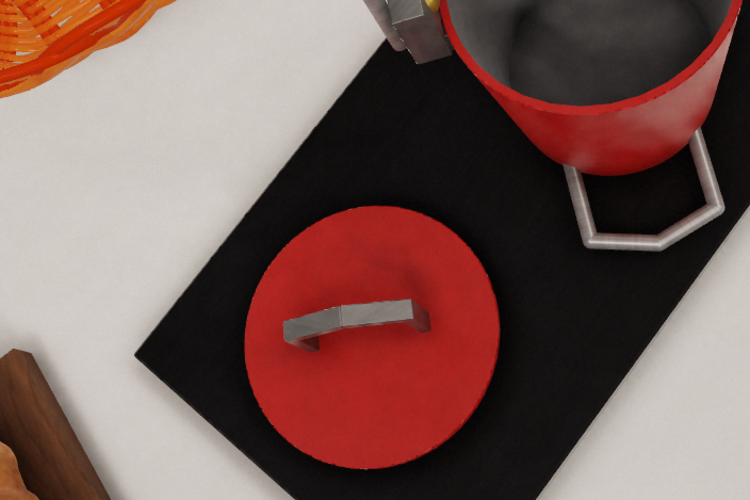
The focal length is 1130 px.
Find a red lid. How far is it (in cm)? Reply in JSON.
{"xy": [339, 358], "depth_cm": 28.2}
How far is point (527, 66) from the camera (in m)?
0.291
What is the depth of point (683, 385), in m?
0.277
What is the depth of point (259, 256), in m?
0.302
